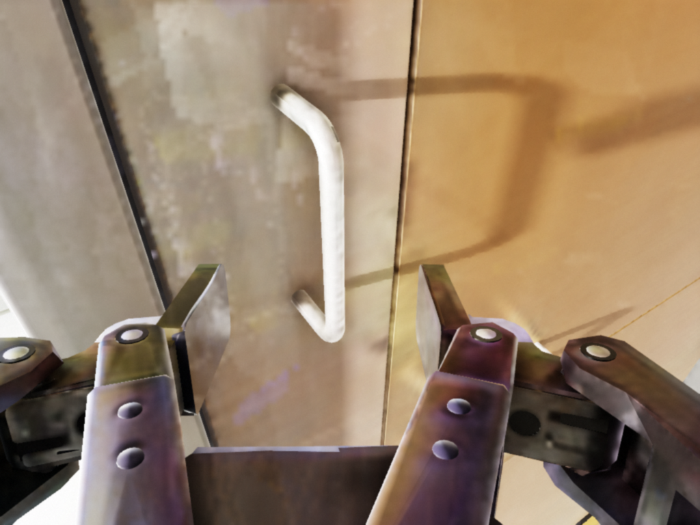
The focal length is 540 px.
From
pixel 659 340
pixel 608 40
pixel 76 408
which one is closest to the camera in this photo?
pixel 76 408

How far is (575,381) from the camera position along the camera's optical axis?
92 mm

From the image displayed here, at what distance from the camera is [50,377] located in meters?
0.10

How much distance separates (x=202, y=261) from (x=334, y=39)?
0.09 m

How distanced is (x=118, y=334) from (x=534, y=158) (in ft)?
0.80

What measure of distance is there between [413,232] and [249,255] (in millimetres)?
88

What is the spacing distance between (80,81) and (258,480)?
0.336ft

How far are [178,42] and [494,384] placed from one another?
0.13 m

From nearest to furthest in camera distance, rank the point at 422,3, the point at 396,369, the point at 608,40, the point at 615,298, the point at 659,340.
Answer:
1. the point at 422,3
2. the point at 608,40
3. the point at 396,369
4. the point at 615,298
5. the point at 659,340

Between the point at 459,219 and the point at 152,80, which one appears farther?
the point at 459,219

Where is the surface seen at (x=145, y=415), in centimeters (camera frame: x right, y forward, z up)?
(-2.7, 7.2, -2.0)

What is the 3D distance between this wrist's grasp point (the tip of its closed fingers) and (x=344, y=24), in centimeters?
9.2

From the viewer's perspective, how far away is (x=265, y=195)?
0.662 feet

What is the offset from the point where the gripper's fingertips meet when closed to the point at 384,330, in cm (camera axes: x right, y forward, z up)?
(2.7, 15.4, -3.0)

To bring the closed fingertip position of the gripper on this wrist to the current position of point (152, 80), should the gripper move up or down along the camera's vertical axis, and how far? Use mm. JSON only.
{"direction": "up", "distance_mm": 60}

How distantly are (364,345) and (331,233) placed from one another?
13.2 centimetres

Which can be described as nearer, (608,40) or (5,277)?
(5,277)

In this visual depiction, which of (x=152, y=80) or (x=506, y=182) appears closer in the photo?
(x=152, y=80)

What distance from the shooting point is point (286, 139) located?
19.3 cm

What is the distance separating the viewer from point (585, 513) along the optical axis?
126.6cm

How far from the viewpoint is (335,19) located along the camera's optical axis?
17.7cm

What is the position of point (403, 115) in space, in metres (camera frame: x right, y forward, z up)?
(0.022, 0.218, 0.059)

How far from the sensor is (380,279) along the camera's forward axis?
10.75 inches

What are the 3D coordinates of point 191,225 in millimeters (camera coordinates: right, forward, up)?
(-56, 191, 13)

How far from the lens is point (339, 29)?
0.18 meters

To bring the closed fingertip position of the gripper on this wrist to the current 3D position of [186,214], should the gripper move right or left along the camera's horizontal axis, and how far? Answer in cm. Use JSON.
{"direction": "left", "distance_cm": 4.9}

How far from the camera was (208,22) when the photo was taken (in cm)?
15.5
